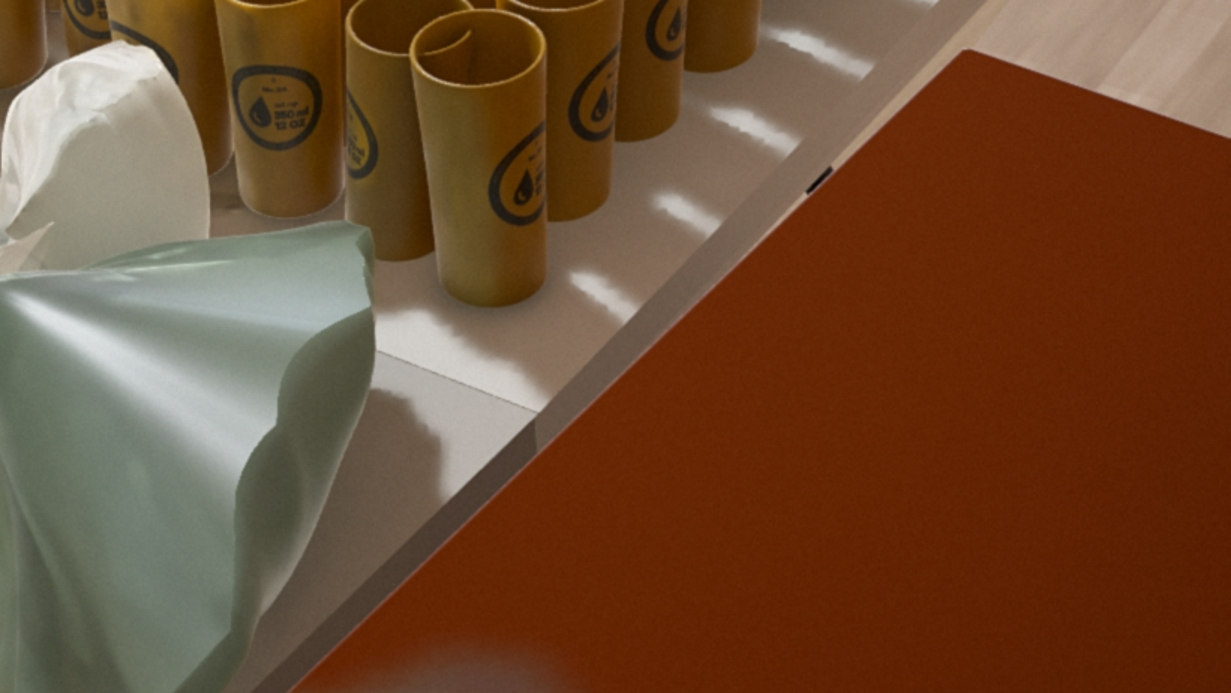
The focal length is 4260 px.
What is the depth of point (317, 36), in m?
2.144
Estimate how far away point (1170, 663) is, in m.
1.825
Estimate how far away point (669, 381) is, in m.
1.992
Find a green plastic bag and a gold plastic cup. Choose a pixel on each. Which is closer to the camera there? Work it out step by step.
Green plastic bag: pixel (66, 558), depth ≈ 189.5 cm
Gold plastic cup: pixel (302, 125), depth ≈ 217.3 cm
Comparison: 189.5 < 217.3
Answer: green plastic bag
